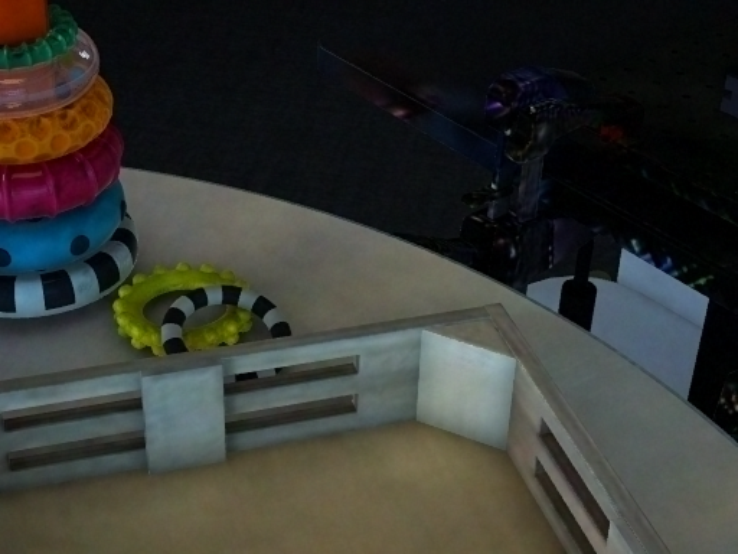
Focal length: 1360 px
Q: How far is the clear ring located at (x=39, y=80) from where the picture was taken?
A: The clear ring located at (x=39, y=80) sits about 593mm away.
Q: What is the depth value of the point at (x=669, y=446)?
A: That's 589mm.
Q: Depth to the striped ring located at (x=232, y=297), please.
A: 638mm from the camera.
Q: I need the actual distance from the clear ring located at (x=39, y=80) to the point at (x=310, y=459), not the on-screen one.
A: 203mm
